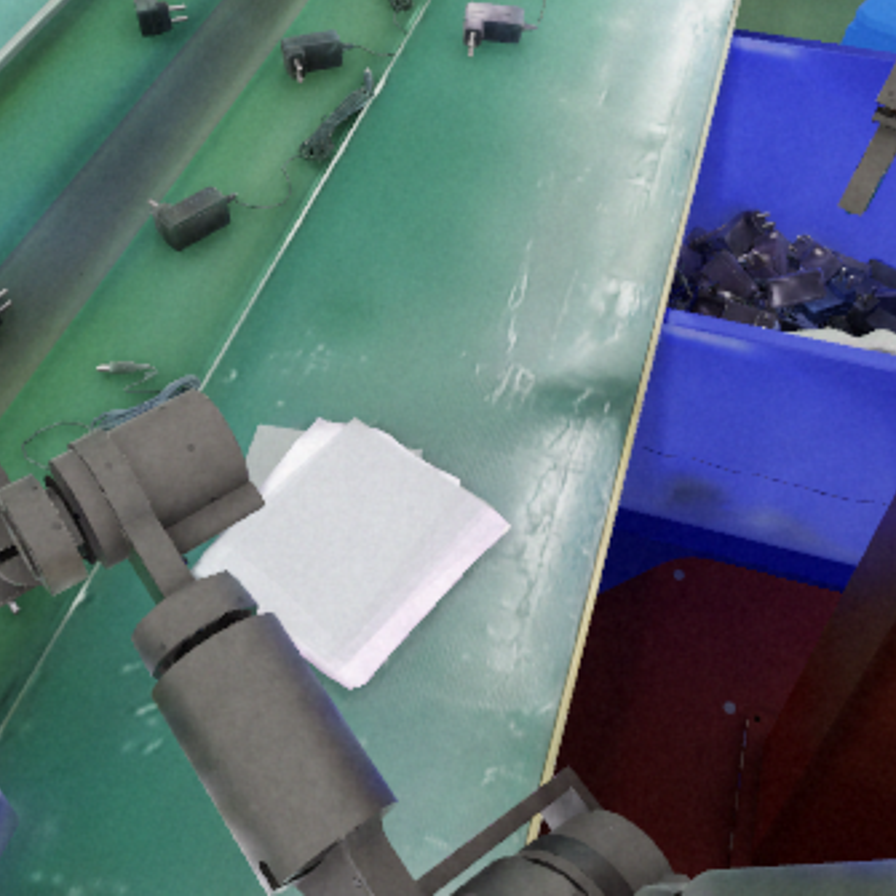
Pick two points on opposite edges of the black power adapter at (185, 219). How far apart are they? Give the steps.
Real size ≈ 6.8 cm
Edge pixels: (155, 226), (229, 211)
Size in the image = √((229 − 155)² + (226 − 211)²) = 76 px
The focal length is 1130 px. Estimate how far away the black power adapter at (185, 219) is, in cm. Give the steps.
Depth = focal length × real size ÷ size in the image = 1130 × 6.8 ÷ 76 = 101.1 cm
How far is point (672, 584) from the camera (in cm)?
121.7
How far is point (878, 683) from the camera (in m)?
0.74
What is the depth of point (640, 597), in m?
1.21
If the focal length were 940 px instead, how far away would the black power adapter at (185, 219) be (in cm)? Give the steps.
Depth = focal length × real size ÷ size in the image = 940 × 6.8 ÷ 76 = 84.1 cm
